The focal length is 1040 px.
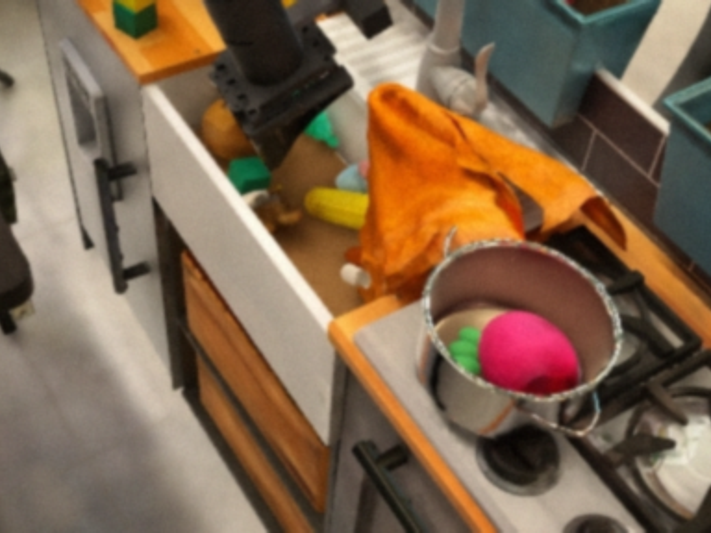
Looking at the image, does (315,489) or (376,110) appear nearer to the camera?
(376,110)

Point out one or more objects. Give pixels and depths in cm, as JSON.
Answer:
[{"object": "stove knob", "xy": [517, 461], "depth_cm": 67.1}, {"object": "steel pot", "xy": [469, 278], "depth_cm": 71.7}, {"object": "cabinet door", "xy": [143, 256], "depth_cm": 122.8}, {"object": "orange towel", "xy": [434, 187], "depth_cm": 73.7}, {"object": "grey faucet spout", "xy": [445, 32], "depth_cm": 86.4}]

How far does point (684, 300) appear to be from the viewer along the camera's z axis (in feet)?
2.653

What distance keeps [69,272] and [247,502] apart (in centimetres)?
46.4

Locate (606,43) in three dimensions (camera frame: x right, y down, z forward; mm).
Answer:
(197, -175, 806)

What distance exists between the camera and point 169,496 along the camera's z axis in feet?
4.269

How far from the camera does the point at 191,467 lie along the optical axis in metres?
1.331

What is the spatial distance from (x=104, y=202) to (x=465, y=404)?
59.0cm

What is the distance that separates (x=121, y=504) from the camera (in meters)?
1.290

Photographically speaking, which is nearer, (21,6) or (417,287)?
(417,287)

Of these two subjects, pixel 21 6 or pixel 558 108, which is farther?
pixel 21 6

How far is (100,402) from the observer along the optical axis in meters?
1.387

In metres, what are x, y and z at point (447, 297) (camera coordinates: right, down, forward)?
(0.064, 0.021, 0.718)

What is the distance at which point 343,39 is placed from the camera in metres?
1.003

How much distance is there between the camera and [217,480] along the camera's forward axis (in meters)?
1.321

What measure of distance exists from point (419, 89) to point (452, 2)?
0.095 metres

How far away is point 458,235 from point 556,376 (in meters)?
0.122

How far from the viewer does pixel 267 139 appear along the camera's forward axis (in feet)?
2.965
